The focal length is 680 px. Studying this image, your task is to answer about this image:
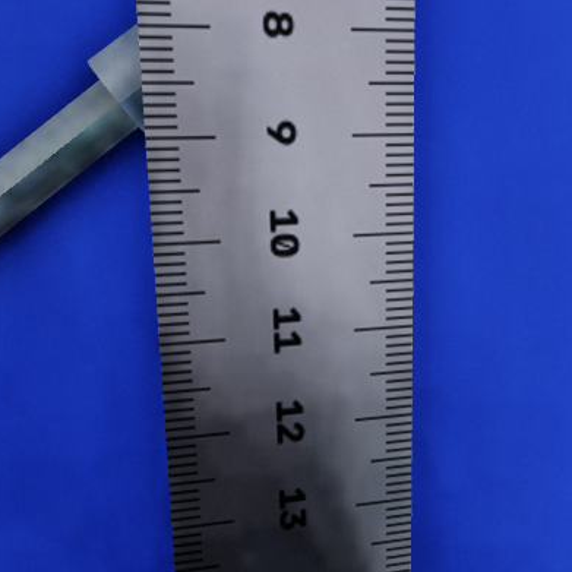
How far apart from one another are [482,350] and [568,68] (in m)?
0.046

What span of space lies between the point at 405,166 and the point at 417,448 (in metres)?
0.057

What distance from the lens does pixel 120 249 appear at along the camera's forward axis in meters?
0.104

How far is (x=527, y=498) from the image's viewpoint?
112mm

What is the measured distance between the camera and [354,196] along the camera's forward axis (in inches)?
2.72

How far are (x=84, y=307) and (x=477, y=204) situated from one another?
0.205ft

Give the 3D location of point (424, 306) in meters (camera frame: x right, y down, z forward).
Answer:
(0.022, 0.003, 0.107)

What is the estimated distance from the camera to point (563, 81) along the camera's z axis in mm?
103

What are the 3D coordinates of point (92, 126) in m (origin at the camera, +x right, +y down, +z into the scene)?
(-0.026, -0.022, 0.094)

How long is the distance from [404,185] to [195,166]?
0.83 inches

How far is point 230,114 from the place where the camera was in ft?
0.215

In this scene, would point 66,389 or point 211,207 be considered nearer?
point 211,207

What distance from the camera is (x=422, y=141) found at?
0.104 metres

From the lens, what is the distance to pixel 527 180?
0.105 m

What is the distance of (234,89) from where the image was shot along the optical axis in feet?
0.214

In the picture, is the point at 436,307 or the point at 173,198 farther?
the point at 436,307
